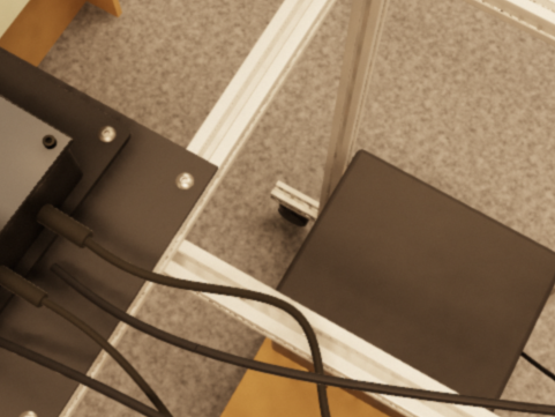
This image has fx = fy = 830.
By my estimate, the point at <13, 285> is 0.358 metres from the camera.
Between the point at <203, 198> and the point at <197, 412>, the nearer to the camera turns out to be the point at <203, 198>.
The estimated depth of the point at <90, 94> from the camera is 1.136 metres.
